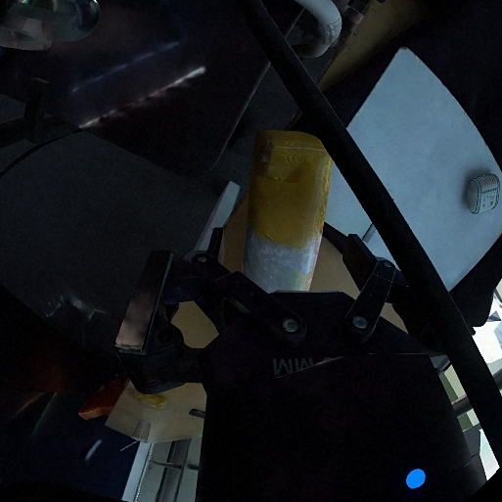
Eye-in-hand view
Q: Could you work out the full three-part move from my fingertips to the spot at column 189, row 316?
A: 119mm left, then 223mm down, then 130mm forward
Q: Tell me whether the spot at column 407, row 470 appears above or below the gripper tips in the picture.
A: Below
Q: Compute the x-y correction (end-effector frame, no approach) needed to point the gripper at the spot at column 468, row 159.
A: 222mm right, then 73mm up
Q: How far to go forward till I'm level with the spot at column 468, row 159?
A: 50mm
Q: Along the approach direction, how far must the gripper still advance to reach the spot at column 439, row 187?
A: 56mm
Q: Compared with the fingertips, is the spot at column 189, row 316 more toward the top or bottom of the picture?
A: Bottom
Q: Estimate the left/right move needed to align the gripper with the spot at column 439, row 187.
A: 188mm right
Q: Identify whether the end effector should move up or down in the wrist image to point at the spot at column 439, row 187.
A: Up
